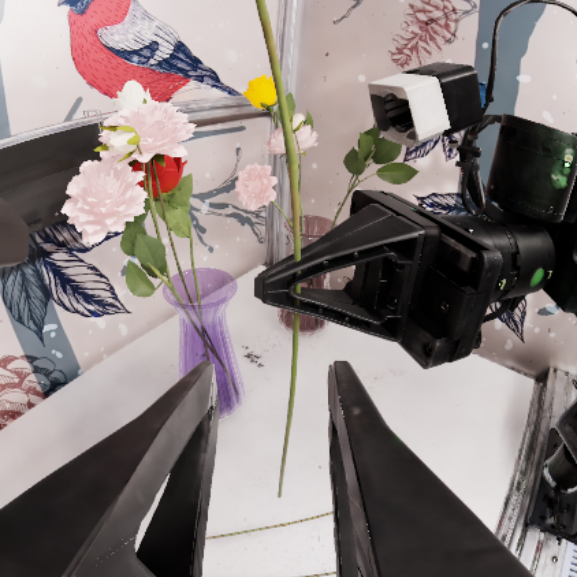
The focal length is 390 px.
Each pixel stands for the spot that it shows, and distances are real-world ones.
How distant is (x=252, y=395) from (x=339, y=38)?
0.703 m

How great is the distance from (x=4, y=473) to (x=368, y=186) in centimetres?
84.4

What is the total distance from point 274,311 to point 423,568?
79.8 cm

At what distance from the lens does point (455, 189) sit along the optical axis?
67.8 cm

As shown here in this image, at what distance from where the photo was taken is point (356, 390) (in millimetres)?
83

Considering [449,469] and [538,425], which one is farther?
[538,425]

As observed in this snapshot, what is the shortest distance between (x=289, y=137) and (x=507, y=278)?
0.509 feet

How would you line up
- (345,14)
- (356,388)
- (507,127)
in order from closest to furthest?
(356,388), (507,127), (345,14)

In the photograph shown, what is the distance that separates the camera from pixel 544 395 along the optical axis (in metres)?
0.628

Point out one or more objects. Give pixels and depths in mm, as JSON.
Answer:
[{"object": "pink carnation flowers", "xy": [253, 188], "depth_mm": 614}, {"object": "pink flower spray", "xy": [137, 137], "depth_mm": 272}]

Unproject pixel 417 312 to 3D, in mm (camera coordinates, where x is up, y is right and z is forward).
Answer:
(-12, 68, 199)

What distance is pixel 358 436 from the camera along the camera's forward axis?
65 mm

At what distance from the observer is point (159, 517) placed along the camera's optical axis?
8.1cm

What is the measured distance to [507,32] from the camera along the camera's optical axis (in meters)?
0.490

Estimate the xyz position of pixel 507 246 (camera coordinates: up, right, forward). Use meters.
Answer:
(0.027, 0.131, 0.210)

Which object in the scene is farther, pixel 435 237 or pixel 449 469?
pixel 449 469

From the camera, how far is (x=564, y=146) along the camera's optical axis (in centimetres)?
18.0

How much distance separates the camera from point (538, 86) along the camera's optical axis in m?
0.502
